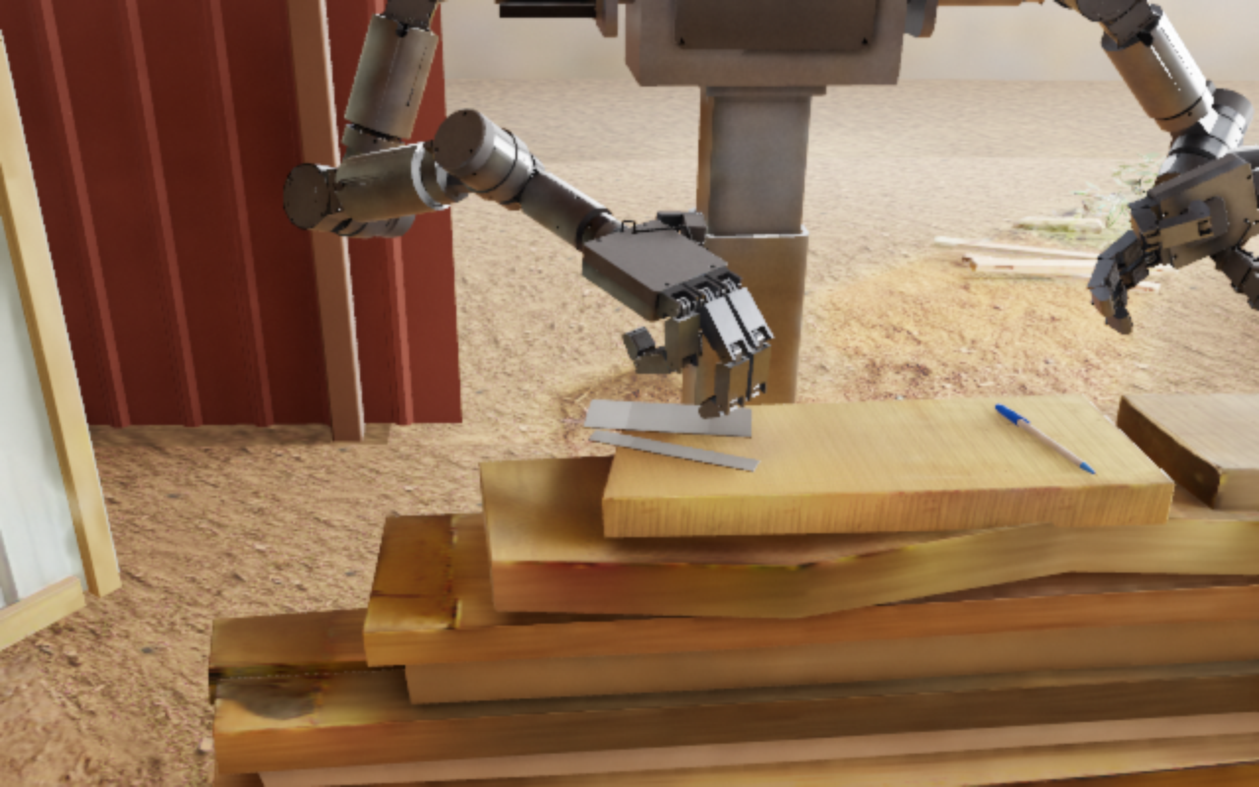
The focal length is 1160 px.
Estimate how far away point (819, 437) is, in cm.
112.0
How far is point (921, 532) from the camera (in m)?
1.05
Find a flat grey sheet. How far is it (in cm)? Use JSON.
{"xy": [740, 418], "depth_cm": 115.0}
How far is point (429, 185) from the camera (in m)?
1.19
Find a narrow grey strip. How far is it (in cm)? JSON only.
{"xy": [634, 445], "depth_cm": 109.4}
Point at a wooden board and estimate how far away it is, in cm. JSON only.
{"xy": [380, 703], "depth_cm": 105.5}
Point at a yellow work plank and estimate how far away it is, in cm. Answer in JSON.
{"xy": [915, 471], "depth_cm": 105.9}
